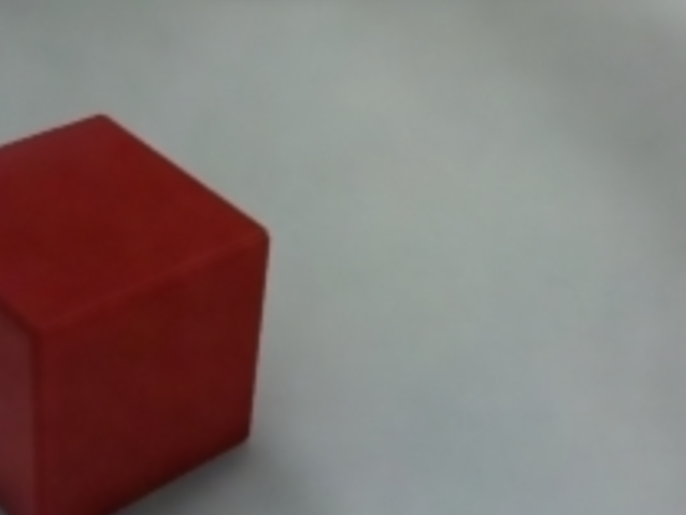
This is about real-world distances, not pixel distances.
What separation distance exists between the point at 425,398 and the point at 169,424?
0.200 ft

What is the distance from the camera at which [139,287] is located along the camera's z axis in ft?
0.650

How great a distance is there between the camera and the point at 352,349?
270 mm

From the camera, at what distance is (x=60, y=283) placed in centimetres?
19.6

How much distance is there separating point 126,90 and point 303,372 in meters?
0.125

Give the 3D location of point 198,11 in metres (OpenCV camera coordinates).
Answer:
(-0.046, -0.077, 0.399)

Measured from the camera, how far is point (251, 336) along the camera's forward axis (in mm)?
225

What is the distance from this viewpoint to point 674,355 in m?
0.282

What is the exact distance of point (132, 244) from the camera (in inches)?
8.14

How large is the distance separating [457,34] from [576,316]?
145 mm

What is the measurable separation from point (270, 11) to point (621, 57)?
111 mm

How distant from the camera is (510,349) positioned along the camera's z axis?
27.7 cm

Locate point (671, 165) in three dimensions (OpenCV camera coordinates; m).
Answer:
(0.088, -0.025, 0.352)

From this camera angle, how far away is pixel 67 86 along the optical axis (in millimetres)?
349

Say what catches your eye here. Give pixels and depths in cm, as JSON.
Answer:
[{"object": "red cube", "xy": [139, 346], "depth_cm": 20.4}]
